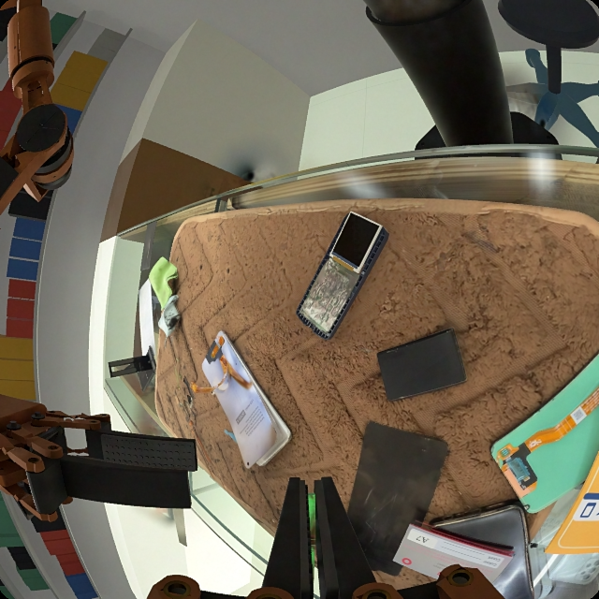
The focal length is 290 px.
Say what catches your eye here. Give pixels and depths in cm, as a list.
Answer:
- smartphone (506, 527): 12.7 cm
- white phone display (252, 434): 29.9 cm
- green backed phone display (546, 487): 11.9 cm
- white paper sheet (149, 328): 56.6 cm
- small black battery (423, 362): 20.0 cm
- parts packet (440, 554): 14.9 cm

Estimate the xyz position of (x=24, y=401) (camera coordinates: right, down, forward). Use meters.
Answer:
(-0.199, 0.074, 0.131)

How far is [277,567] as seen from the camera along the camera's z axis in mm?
49

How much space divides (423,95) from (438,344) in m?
0.40

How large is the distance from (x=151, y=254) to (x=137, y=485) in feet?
1.96

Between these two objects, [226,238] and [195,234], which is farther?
[195,234]

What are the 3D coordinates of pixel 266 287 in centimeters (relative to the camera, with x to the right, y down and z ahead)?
(-3.8, -1.3, 32.4)

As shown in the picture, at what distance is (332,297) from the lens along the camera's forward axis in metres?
0.25

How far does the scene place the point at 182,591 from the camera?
0.03 m

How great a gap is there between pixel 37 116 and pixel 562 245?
1.515 ft

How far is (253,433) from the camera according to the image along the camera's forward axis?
0.980 ft

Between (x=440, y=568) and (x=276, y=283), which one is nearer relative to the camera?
(x=440, y=568)

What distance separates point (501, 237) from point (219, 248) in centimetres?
34.6

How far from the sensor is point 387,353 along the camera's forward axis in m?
0.22

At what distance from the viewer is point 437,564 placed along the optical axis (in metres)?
0.15

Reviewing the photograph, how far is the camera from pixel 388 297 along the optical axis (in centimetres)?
22.8

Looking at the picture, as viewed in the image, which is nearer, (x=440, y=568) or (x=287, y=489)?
(x=287, y=489)

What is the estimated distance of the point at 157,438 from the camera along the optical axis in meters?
0.15
